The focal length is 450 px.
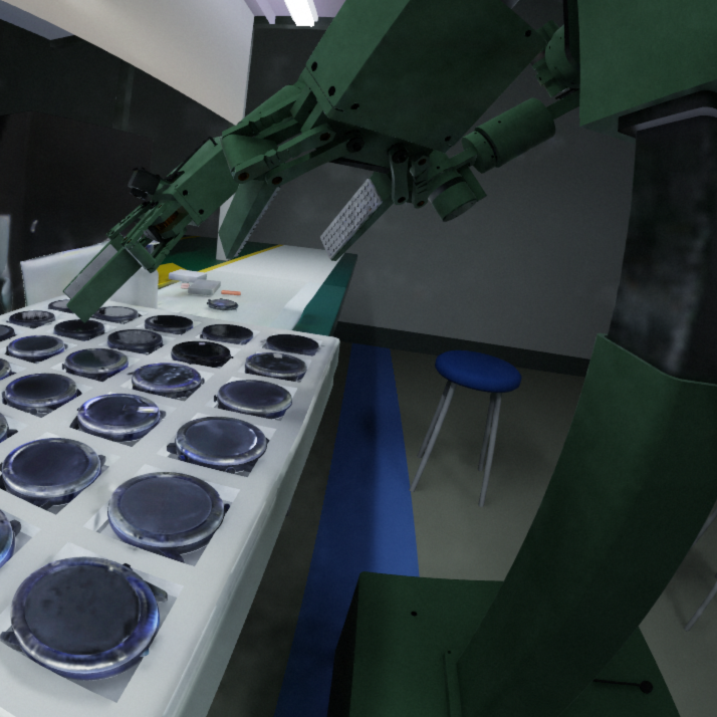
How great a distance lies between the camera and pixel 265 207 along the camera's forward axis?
0.245 meters

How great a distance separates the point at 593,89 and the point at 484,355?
1315 millimetres

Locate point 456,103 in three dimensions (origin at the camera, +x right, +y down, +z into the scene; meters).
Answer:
(0.057, -0.132, 0.208)

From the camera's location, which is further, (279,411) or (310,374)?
(310,374)

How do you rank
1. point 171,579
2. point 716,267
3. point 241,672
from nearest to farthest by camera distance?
point 171,579 → point 716,267 → point 241,672

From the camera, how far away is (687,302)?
0.297m

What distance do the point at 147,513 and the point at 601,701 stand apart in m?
0.788

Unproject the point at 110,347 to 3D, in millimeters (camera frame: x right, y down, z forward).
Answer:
(-206, -7, 335)

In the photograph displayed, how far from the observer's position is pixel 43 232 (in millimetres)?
466

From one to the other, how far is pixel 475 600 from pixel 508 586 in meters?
0.282

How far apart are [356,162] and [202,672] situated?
0.251m

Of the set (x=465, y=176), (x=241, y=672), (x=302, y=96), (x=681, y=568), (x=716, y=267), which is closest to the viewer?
(x=302, y=96)

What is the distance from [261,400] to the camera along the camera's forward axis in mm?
286

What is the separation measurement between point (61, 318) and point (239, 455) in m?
0.299

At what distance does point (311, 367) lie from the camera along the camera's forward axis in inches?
14.51

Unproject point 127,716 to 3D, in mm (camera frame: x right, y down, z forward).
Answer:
(-56, 100, 83)

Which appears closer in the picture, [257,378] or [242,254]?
[257,378]

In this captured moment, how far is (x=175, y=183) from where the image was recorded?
0.357 meters

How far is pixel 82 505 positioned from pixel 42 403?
0.103m

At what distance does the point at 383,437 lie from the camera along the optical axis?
6.523 ft

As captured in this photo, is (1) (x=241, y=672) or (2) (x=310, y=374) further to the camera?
(1) (x=241, y=672)

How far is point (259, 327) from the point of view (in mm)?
458

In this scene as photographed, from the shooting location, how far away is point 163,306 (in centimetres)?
68.3
